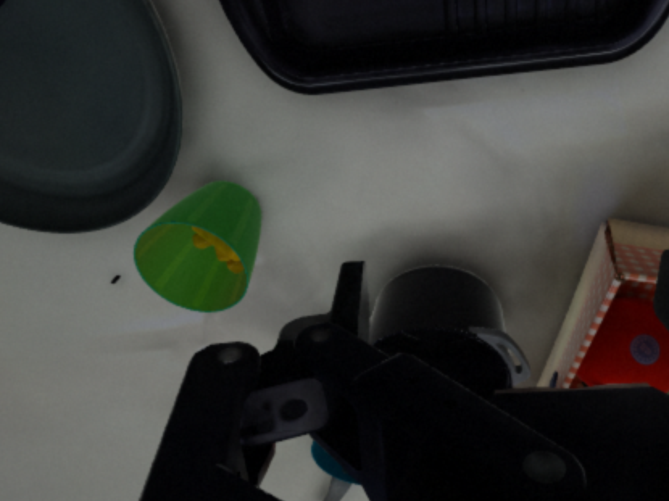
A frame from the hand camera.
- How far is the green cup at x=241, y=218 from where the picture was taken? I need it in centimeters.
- about 39.7 centimetres
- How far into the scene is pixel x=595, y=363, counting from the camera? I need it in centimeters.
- about 38.1 centimetres
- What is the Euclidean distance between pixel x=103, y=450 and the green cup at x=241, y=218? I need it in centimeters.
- about 45.8 centimetres
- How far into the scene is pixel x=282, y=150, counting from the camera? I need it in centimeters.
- about 41.2 centimetres
